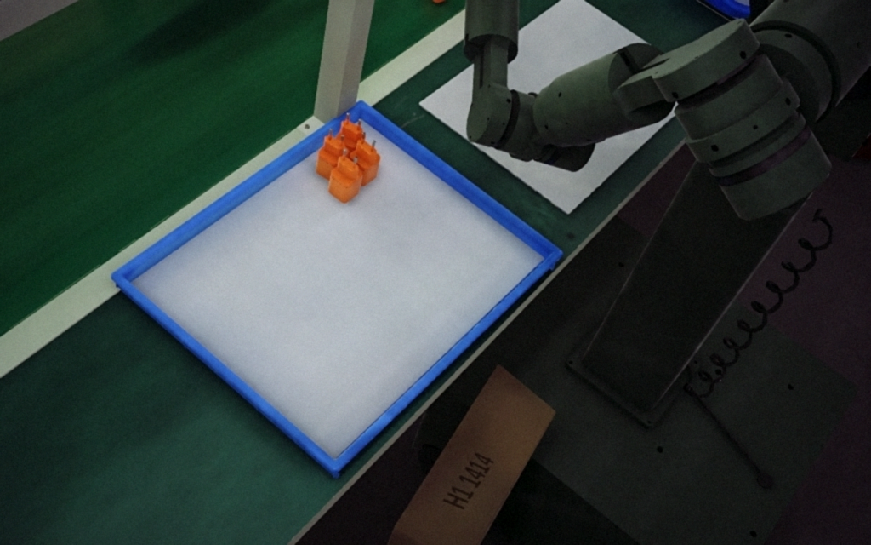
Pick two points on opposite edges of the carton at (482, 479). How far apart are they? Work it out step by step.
Actual size ≈ 10.9 cm
Opposite edges: (441, 453), (507, 495)
Size in pixels = √((507 − 441)² + (495 − 453)²) = 78 px
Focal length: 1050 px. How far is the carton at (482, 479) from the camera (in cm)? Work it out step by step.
Distance = focal length × actual size ÷ size in pixels = 1050 × 10.9 ÷ 78 = 146.7 cm
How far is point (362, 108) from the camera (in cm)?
145.2
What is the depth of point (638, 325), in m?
1.654
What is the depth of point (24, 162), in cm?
132.9
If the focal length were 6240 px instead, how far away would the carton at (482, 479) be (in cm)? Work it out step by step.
Distance = focal length × actual size ÷ size in pixels = 6240 × 10.9 ÷ 78 = 872.0 cm
